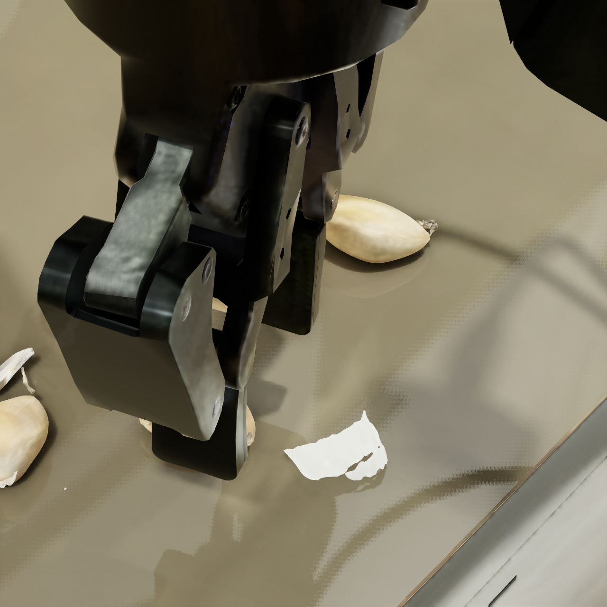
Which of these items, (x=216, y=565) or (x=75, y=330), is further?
(x=216, y=565)

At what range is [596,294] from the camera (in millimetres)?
486

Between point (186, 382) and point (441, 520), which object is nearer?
point (186, 382)

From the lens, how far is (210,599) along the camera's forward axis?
413mm

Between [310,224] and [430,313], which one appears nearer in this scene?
[310,224]

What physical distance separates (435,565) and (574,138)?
0.164m

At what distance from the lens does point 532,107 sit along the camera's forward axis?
0.537m

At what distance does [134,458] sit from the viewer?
1.442 ft

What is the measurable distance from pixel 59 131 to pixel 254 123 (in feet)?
0.653

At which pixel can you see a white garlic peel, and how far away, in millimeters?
(364, 438), 439 millimeters

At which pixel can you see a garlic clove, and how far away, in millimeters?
(364, 216), 480 millimeters

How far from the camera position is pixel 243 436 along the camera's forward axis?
0.400m

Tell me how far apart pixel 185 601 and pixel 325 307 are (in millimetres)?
101

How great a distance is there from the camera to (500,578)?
0.508 metres

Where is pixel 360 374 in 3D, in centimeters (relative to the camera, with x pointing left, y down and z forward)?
(-1.5, 1.9, 46.2)

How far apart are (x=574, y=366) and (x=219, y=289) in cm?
14.4

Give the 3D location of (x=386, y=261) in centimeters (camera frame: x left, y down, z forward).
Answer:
(-2.3, -1.2, 48.6)

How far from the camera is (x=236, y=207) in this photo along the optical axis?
0.338 metres

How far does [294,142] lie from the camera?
0.338 metres
